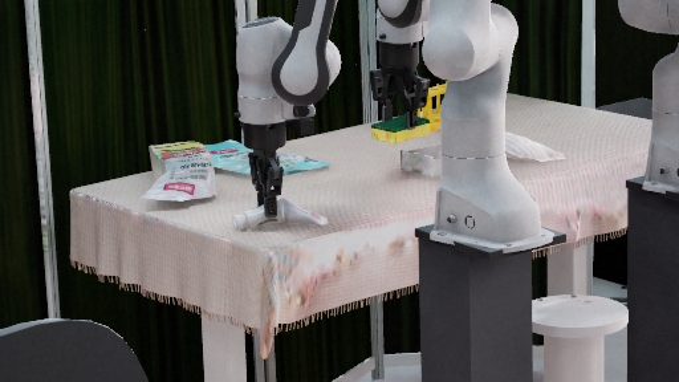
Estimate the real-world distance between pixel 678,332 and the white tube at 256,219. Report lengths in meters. About 0.83 metres.
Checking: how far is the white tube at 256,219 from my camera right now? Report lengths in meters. About 3.67 metres.
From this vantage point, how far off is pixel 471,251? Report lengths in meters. About 3.49 metres.
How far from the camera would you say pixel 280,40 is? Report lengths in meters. About 3.59 metres.
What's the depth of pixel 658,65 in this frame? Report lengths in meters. About 3.82 metres.
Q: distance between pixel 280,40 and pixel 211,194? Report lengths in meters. About 0.43 metres.
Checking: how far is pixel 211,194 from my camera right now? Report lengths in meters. About 3.89 metres.
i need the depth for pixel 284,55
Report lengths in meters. About 3.50 metres.
